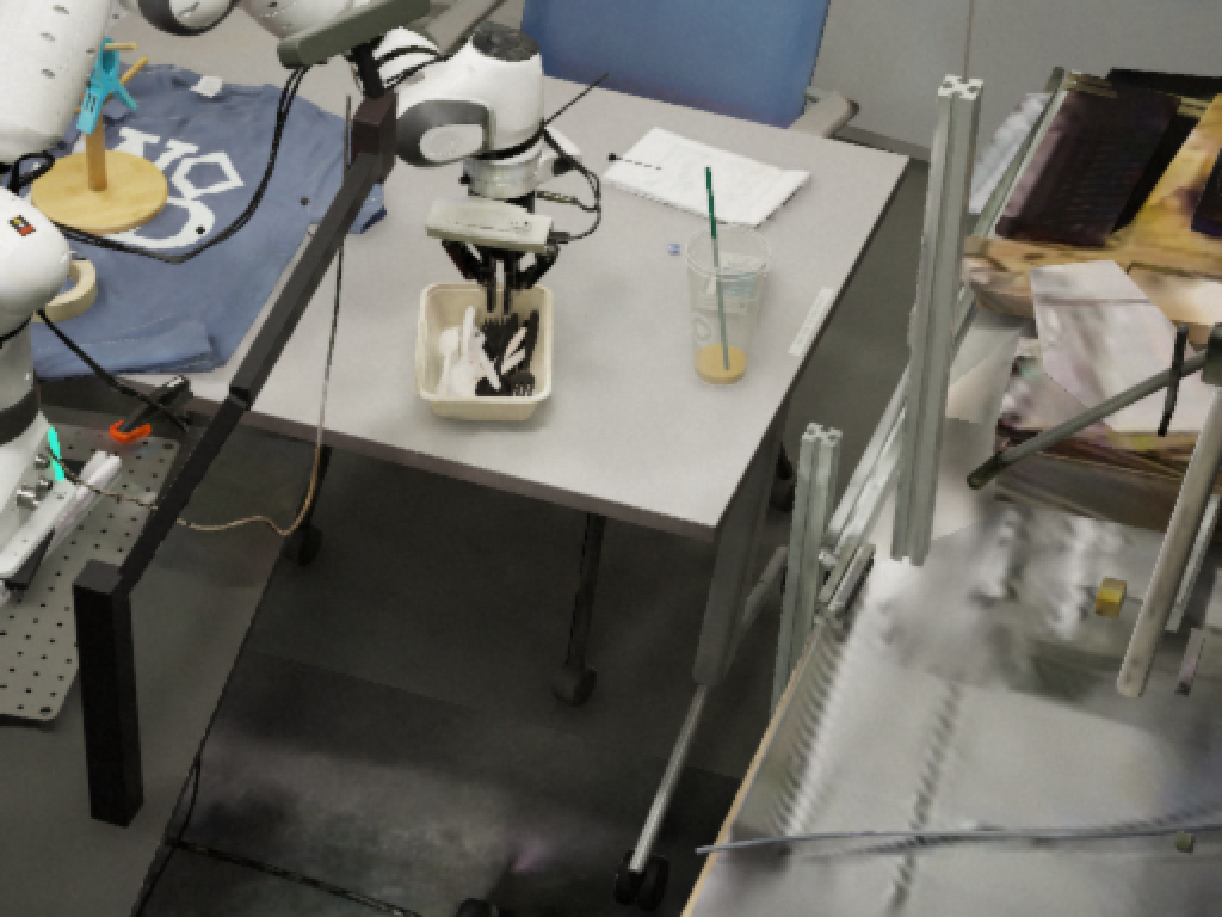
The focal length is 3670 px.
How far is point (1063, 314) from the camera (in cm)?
413.6
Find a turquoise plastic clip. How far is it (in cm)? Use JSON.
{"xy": [96, 87], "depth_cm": 428.6}
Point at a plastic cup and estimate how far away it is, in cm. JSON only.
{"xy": [710, 299], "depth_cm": 407.9}
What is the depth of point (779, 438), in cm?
437.5
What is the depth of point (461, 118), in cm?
387.8
